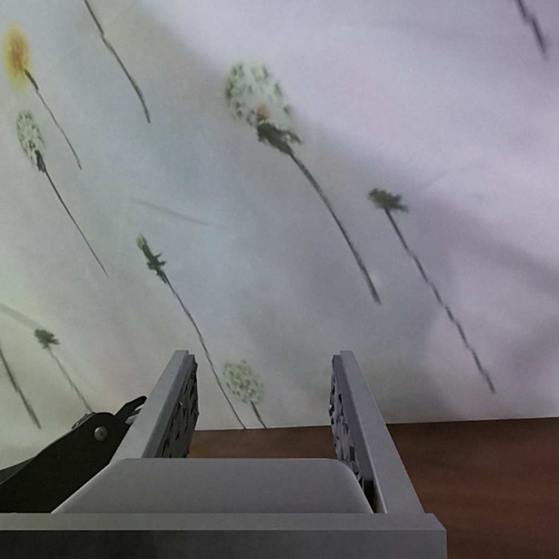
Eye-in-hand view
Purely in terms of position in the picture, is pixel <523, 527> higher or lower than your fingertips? Lower.
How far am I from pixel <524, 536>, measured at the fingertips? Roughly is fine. About 25 cm.
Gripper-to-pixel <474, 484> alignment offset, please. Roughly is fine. 16 cm right and 19 cm down.
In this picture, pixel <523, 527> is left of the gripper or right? Right.
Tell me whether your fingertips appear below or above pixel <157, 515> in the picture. Above.
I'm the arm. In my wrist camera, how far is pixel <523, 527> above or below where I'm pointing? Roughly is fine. 17 cm down.
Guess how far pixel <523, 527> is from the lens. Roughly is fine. About 29 cm.
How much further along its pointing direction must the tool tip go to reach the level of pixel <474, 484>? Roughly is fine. About 15 cm.
